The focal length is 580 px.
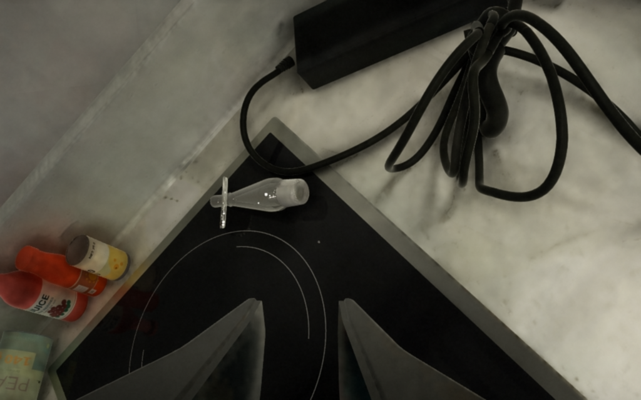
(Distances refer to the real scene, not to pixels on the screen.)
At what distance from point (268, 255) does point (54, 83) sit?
213 mm

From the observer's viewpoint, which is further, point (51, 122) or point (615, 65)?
point (51, 122)

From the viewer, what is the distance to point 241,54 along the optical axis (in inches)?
19.95

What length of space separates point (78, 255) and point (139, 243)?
0.185 feet

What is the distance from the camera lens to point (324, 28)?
47.4 centimetres

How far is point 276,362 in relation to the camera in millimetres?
398

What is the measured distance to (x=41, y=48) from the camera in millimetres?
427

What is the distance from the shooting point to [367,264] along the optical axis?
1.291ft

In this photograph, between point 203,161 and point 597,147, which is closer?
point 597,147

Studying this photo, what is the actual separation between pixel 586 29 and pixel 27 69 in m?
0.40

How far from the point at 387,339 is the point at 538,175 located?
1.022 feet

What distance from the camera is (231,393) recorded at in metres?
0.08

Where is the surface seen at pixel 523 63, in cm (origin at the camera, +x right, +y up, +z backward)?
(14.1, 9.5, -40.1)

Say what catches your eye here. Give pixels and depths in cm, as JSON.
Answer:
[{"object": "red-orange bottle", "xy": [44, 261], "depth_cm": 47.6}, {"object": "small container", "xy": [111, 259], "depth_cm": 50.1}]

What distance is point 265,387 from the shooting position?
0.39m

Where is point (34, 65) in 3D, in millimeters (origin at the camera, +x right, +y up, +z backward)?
(-213, 100, -431)

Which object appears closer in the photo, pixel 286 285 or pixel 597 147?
pixel 597 147

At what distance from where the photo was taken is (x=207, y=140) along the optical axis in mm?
534
